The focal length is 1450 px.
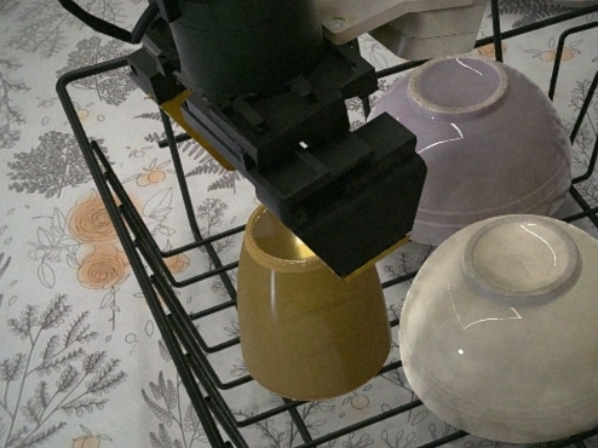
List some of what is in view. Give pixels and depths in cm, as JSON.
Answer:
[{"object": "cream white bowl", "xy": [498, 365], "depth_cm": 63.4}, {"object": "black wire dish rack", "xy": [184, 328], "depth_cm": 65.9}]

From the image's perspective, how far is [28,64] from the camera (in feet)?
3.095

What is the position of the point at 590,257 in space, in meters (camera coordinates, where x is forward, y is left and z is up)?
(0.654, -0.131, -0.015)

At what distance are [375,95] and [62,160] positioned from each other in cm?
19.4

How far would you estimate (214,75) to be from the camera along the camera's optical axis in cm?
55.1

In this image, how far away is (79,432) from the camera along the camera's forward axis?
718 millimetres

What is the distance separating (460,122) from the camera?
0.726m

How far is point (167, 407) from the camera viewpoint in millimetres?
724

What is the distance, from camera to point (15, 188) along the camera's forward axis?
33.70 inches

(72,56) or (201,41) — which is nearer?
(201,41)

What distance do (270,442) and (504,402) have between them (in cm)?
12.4

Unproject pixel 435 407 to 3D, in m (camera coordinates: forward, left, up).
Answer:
(0.665, -0.062, -0.084)

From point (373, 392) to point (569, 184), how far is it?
0.154m

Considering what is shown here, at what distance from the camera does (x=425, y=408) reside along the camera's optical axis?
2.321 ft

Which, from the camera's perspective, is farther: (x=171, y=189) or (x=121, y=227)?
(x=171, y=189)

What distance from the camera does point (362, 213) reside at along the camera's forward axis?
56.2cm

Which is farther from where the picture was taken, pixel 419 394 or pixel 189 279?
pixel 189 279

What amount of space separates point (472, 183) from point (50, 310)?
0.237m
